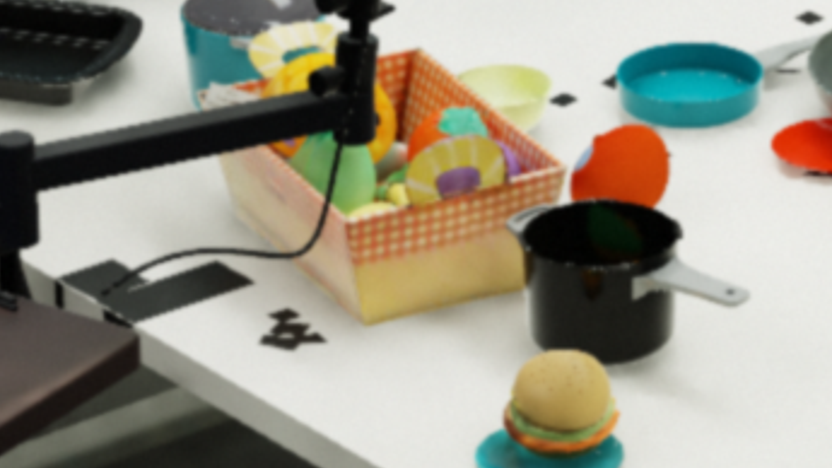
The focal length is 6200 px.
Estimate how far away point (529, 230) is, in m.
4.422
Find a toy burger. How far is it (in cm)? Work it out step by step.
Location: (565, 418)
Endpoints: (521, 444), (601, 364)
Span in the image = sqrt((601 - 521)^2 + (444 - 364)^2) = 113 px
True span ≈ 7.7 cm
Distance from the camera = focal length * true span / span in the image = 6200 * 7.7 / 113 = 422.5 cm
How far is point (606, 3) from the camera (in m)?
5.001
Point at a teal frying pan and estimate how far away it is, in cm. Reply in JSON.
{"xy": [702, 85], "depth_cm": 484.5}
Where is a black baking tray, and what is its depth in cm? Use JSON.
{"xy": [39, 49], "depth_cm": 491.3}
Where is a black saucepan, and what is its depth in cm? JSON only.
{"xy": [596, 271], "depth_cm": 435.4}
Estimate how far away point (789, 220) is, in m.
4.622
